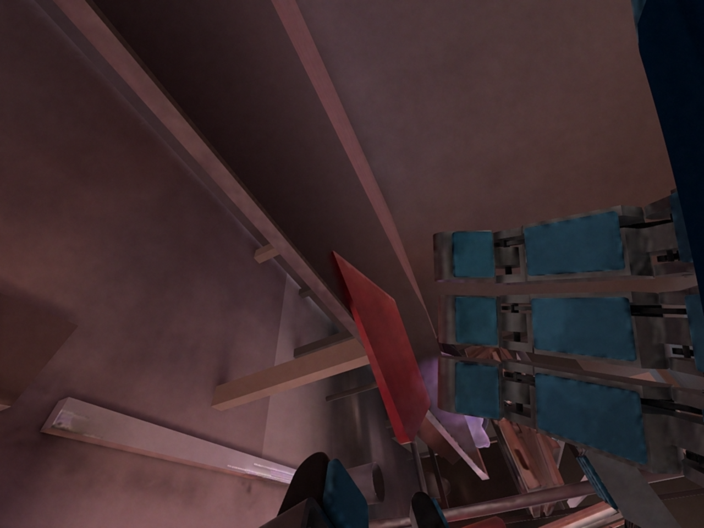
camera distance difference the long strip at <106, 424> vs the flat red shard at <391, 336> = 49.6 centimetres.
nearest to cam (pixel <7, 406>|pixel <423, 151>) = Pixel <7, 406>.
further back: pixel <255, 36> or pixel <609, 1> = Pixel <609, 1>.
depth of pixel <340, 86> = 115.0 centimetres.
